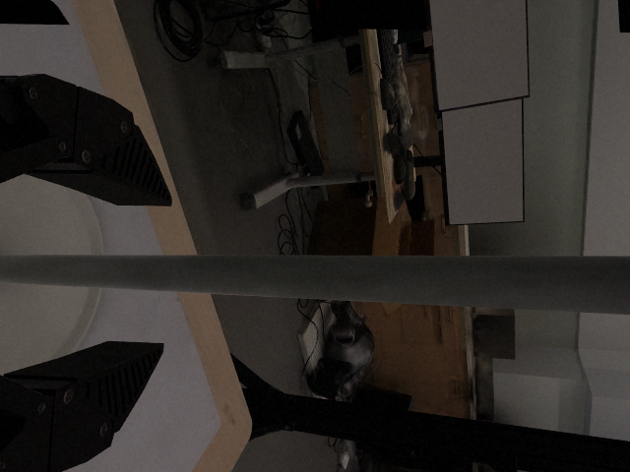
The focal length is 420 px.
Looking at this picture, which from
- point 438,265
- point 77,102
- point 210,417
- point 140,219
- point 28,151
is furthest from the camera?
point 210,417

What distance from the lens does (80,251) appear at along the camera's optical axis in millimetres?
354

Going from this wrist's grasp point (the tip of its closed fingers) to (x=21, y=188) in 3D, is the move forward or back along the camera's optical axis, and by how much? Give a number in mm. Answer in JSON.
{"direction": "forward", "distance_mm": 107}

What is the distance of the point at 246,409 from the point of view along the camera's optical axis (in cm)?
65.0

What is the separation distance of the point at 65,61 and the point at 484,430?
126.7 centimetres

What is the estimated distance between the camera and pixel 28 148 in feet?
0.342

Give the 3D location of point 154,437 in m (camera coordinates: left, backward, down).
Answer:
(0.171, -0.442, 0.214)

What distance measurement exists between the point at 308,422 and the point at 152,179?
1.312 m

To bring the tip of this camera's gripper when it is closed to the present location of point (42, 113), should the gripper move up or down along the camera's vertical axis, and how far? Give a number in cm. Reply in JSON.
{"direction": "up", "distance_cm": 5.1}

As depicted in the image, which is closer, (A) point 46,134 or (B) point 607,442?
(A) point 46,134

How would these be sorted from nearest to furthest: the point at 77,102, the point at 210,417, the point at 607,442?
the point at 77,102, the point at 210,417, the point at 607,442

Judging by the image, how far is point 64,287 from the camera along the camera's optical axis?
339 mm

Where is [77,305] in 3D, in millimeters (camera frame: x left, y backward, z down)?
(202, -350, 59)

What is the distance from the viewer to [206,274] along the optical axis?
0.629 feet

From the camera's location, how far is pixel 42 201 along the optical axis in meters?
0.324

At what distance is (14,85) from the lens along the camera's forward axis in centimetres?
10.3

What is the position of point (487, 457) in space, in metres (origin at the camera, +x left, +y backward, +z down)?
(-0.459, -1.135, 0.591)

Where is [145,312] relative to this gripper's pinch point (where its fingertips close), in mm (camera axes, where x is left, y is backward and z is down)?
(96, -233, 62)

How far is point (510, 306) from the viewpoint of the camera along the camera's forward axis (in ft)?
0.481

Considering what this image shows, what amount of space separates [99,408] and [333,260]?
9.9cm

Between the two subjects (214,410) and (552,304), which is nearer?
(552,304)

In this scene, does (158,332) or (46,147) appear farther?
(158,332)

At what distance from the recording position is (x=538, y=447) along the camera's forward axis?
3.607 ft

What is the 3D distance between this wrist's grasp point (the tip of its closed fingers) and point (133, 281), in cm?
1.4

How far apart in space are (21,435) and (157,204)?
0.110 meters

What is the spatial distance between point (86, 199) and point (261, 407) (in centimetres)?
118.8

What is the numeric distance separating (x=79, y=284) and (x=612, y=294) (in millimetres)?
243
